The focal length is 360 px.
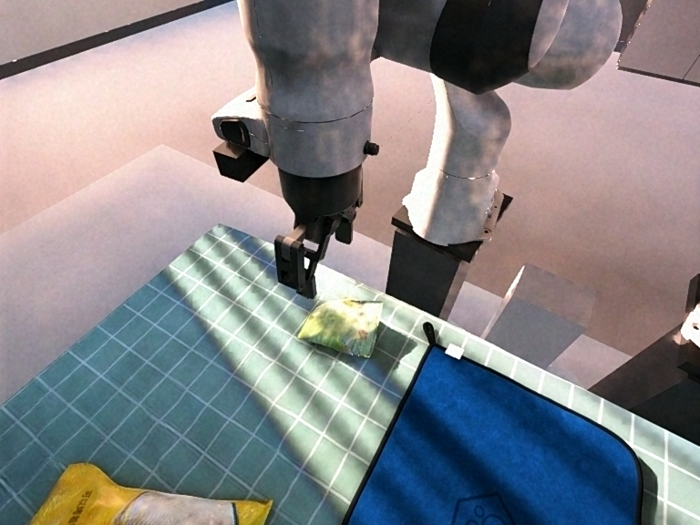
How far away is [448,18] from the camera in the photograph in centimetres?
21.6

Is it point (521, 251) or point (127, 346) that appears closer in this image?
point (127, 346)

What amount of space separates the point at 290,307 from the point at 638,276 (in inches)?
62.66

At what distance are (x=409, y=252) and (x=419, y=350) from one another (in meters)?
0.24

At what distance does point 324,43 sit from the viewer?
20.6cm

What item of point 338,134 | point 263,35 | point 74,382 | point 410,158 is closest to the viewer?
point 263,35

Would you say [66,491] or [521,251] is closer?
[66,491]

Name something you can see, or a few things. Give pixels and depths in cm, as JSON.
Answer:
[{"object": "yellow green packet", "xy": [355, 324], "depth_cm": 53.8}]

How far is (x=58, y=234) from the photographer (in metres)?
1.60

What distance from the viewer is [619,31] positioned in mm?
386

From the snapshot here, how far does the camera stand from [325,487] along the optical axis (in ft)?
1.39

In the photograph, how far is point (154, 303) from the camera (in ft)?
1.92

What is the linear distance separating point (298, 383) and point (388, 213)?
131.1 centimetres

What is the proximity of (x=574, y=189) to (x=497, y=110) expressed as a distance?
1673 millimetres

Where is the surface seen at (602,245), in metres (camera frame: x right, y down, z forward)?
(1.133, -0.076, 1.607)

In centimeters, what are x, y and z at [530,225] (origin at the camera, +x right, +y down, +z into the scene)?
(84.8, -17.4, 168.4)

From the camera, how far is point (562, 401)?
0.49 metres

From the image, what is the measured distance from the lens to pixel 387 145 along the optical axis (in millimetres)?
2105
